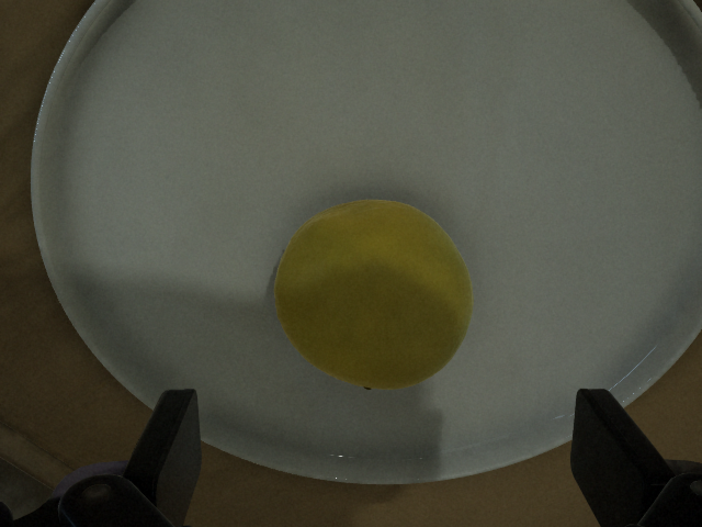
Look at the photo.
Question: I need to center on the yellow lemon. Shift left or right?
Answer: right

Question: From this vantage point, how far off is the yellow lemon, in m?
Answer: 0.226 metres

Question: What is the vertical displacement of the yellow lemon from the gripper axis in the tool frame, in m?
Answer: up: 0.004 metres

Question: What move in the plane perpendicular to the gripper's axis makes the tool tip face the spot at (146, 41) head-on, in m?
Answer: left: 0.078 metres, up: 0.086 metres

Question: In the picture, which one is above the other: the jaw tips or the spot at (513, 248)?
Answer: the spot at (513, 248)

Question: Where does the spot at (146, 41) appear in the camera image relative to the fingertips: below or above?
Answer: above

